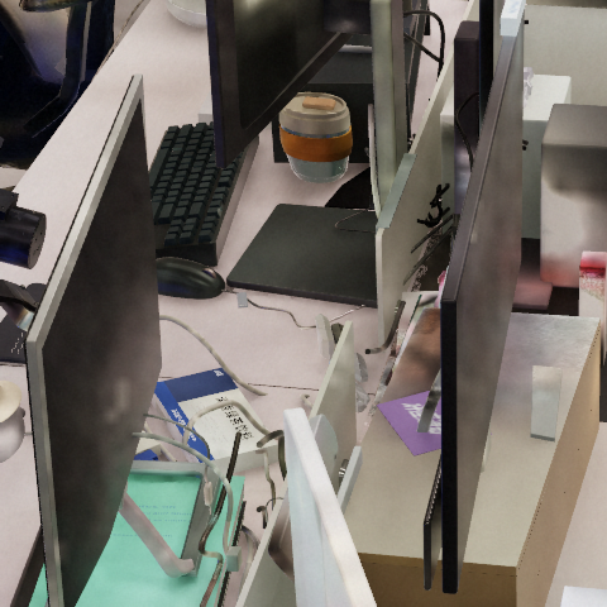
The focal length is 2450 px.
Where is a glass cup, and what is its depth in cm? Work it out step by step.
Location: (320, 147)
Edge pixels: (316, 92), (316, 183)
Size in pixels = 183 - 92 = 91 px
Physical size ~ 12.3 cm
Distance from the camera = focal length * physical size / size in pixels = 2450 * 12.3 / 91 = 331.2 cm
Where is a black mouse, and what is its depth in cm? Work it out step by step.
Location: (173, 281)
Edge pixels: (187, 298), (192, 260)
Size in pixels = sqrt((192 - 187)**2 + (298 - 260)**2) = 38 px
Physical size ~ 4.9 cm
Distance from the camera = focal length * physical size / size in pixels = 2450 * 4.9 / 38 = 315.9 cm
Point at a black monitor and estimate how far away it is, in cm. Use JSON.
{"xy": [94, 292], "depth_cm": 218.0}
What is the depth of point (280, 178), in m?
3.308
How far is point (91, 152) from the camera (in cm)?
338.1
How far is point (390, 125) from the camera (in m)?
2.976
